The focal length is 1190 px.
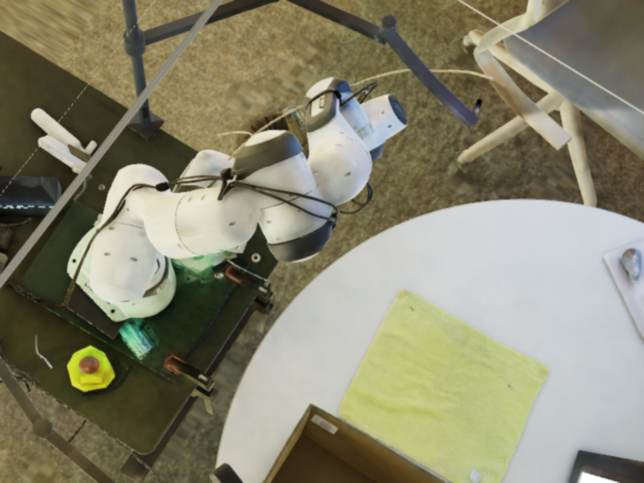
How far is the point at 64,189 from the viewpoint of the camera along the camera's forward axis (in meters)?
2.53

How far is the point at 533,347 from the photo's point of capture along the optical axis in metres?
2.56

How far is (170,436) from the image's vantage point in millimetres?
3058

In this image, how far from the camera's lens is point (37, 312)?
8.019ft

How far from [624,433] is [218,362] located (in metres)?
1.10

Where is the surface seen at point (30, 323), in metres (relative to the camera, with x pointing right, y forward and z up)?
(-0.597, 2.436, -0.168)

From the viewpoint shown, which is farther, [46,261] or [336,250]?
[336,250]

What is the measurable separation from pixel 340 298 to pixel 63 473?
1021 mm

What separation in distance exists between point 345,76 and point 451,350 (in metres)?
1.22

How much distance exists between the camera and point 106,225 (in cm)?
207.1

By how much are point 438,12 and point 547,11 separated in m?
0.74

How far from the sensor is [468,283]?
2.59 m

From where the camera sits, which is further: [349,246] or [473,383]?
[349,246]

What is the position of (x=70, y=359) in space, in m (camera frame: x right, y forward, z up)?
(-0.513, 2.421, -0.240)

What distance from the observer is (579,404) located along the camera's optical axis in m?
2.53

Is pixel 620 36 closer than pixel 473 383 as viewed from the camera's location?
No

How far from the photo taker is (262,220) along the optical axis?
192.7 centimetres
